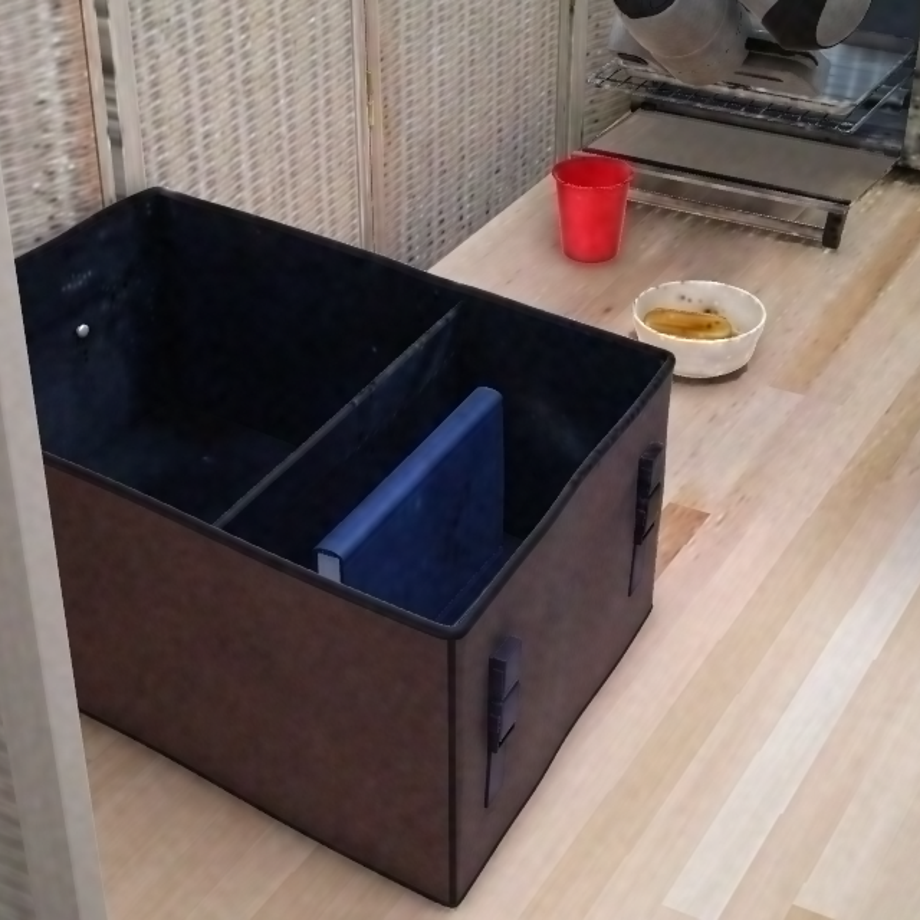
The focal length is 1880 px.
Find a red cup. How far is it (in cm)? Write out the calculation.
Position in the image: (597, 180)
Edges: (592, 155), (592, 263)
Apparent span = 263 − 155 = 108 px
Actual span ≈ 10.4 cm
Distance = focal length × actual span ÷ apparent span = 1880 × 10.4 ÷ 108 = 181.0 cm
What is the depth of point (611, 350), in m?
1.226
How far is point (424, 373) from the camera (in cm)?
125.8
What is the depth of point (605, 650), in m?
1.217
